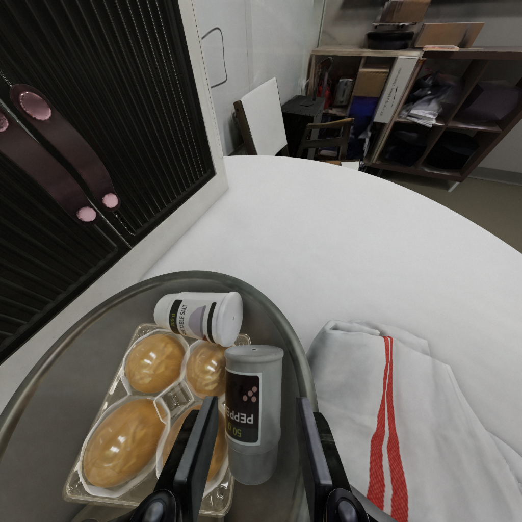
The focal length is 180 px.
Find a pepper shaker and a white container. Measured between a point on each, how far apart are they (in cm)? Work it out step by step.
Pepper shaker: pixel (258, 454), depth ≈ 10.3 cm
White container: pixel (201, 323), depth ≈ 13.3 cm
Offset across the image ≈ 7.9 cm
Depth offset = 13.3 - 10.3 = 3.0 cm
Straight-line distance = √(offset across the image² + depth offset²) = √(7.9² + 3.0²) = 8.5 cm
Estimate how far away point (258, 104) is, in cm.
85.6
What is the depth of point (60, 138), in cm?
13.5
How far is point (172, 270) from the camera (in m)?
0.266
